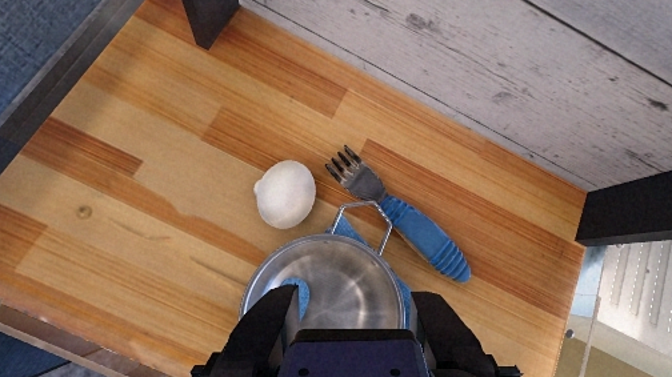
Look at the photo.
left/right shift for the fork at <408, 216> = right by 4 cm
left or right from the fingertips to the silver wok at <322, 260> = left
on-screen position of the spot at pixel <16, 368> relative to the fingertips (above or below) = below
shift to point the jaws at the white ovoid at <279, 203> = left by 5 cm / up by 3 cm
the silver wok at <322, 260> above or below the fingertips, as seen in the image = above
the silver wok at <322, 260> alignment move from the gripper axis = left by 2 cm / down by 2 cm
